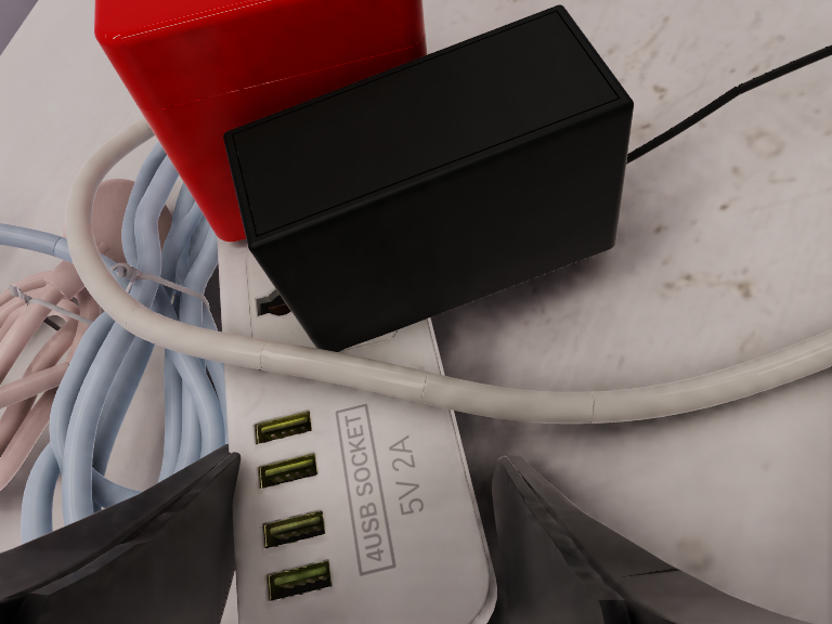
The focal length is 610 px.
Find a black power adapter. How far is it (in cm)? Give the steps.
Pixel: (351, 259)
Opposite edges: (252, 253), (633, 108)
Apparent size = √((633 − 252)² + (253 − 108)²) = 408 px
Actual size ≈ 7.0 cm
Distance from the camera = focal length × actual size ÷ apparent size = 610 × 7.0 ÷ 408 = 10.5 cm
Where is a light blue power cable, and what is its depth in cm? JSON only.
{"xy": [30, 241], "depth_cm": 19.7}
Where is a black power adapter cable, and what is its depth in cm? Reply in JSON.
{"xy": [647, 146], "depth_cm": 13.8}
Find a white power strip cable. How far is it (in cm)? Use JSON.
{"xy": [673, 398], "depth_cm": 12.8}
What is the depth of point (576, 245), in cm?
13.5
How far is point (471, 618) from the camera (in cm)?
11.1
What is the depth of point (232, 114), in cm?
12.3
